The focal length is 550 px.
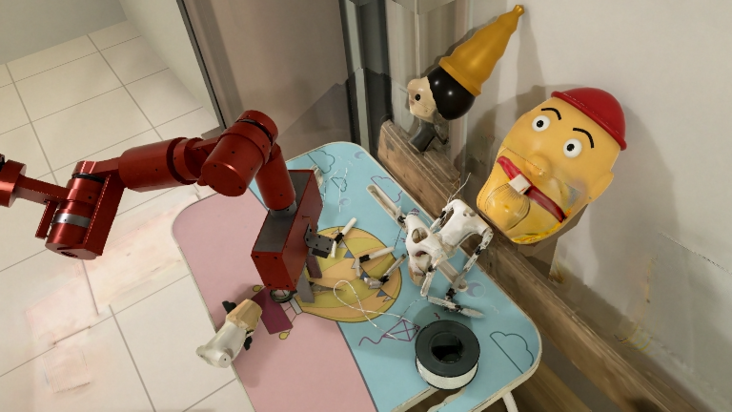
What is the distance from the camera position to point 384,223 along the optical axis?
96.4 cm

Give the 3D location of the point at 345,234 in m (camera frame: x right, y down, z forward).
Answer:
(-0.035, 0.049, 0.951)

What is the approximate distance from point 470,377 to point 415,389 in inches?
3.01

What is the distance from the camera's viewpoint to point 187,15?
179.2cm

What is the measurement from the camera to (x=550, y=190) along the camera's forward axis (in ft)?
2.594

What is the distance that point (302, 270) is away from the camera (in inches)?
30.50

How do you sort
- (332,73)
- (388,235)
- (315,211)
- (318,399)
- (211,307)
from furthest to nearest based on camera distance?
(332,73) → (388,235) → (211,307) → (315,211) → (318,399)

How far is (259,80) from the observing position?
160.2cm

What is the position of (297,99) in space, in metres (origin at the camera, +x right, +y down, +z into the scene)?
(-0.181, -0.282, 1.460)

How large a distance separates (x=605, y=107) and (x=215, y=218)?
67.6cm

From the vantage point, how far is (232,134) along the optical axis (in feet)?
2.011

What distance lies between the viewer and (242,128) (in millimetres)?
615

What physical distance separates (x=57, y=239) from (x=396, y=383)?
47.8 centimetres

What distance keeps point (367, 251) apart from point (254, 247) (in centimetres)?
26.2

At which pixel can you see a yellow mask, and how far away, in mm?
(537,204), 800 mm

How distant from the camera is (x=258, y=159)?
2.026 feet

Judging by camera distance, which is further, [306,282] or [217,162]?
[306,282]

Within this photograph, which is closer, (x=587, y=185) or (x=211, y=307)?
(x=587, y=185)
